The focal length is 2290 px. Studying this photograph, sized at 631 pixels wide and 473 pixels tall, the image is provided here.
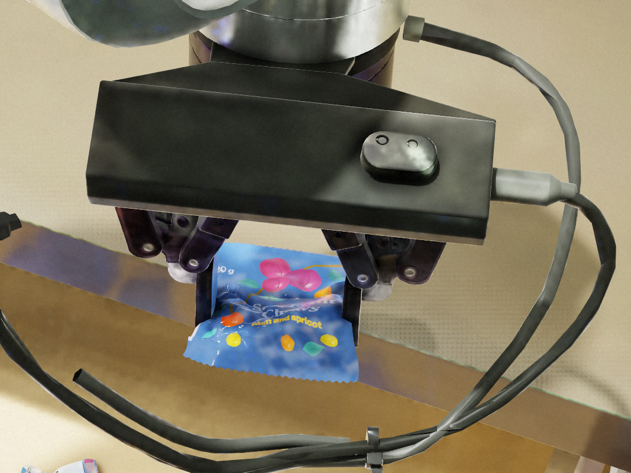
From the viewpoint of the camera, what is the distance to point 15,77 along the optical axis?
1.064 metres

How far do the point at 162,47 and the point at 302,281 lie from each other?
0.596 feet

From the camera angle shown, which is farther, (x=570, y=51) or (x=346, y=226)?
(x=570, y=51)

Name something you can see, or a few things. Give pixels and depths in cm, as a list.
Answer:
- blue sachet (290, 298): 93.2 cm

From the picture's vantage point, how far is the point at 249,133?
0.751 metres

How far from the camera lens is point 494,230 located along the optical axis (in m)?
1.006

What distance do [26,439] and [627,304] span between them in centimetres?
32.8

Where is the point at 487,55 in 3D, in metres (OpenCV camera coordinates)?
(0.061, -0.064, 0.814)

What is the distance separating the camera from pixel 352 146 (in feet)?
2.459

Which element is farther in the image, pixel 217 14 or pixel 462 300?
pixel 462 300

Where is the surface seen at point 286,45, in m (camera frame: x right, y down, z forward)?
(-0.010, -0.064, 0.771)

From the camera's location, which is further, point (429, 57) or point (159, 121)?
point (429, 57)

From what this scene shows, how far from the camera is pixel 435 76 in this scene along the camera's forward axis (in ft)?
3.480

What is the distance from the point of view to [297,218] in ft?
2.461

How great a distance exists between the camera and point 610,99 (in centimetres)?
105.1

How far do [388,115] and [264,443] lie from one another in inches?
4.87

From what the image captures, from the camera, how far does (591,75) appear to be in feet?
3.477

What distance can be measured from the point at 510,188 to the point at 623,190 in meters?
0.275
